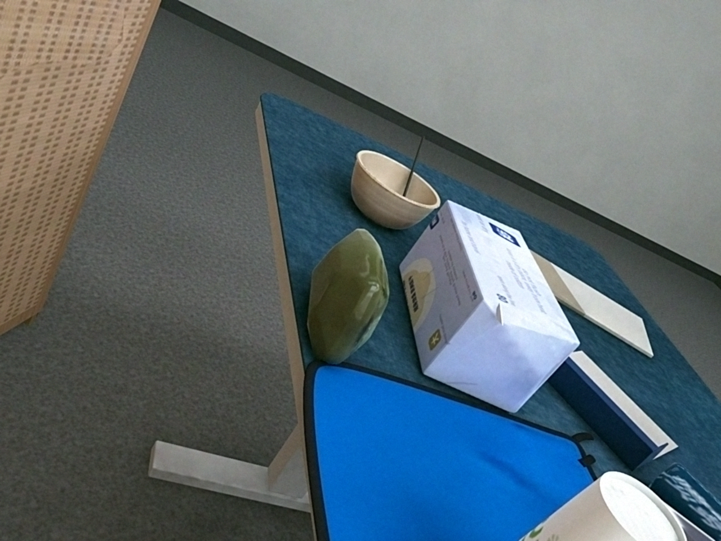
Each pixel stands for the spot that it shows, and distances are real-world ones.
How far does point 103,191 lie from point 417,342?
5.248ft

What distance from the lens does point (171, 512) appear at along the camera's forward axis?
4.136ft

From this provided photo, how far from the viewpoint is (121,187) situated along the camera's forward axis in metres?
2.070

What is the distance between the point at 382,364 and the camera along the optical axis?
0.614 m

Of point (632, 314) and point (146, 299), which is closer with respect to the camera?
point (632, 314)

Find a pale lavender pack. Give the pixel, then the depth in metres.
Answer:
(448, 282), 0.656 metres

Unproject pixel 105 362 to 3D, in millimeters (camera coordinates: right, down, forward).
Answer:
(-558, 200, 1472)

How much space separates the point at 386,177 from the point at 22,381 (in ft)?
2.877

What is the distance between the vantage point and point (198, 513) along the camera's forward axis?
129.0 centimetres

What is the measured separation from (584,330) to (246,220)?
155.4cm

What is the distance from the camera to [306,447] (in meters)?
0.474

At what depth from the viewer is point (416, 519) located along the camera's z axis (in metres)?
0.472

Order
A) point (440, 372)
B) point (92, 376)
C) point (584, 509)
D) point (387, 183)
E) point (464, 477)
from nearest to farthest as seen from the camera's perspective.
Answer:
1. point (584, 509)
2. point (464, 477)
3. point (440, 372)
4. point (387, 183)
5. point (92, 376)

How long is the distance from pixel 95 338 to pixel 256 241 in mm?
798

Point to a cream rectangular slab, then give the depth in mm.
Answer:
[559, 287], 1022 mm

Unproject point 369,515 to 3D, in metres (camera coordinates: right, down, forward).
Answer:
(0.006, 0.164, 0.452)

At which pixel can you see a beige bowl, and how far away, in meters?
[374, 194], 0.824 meters

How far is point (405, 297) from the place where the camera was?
74.5cm

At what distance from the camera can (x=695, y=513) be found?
2.078 feet

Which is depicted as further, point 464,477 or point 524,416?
point 524,416
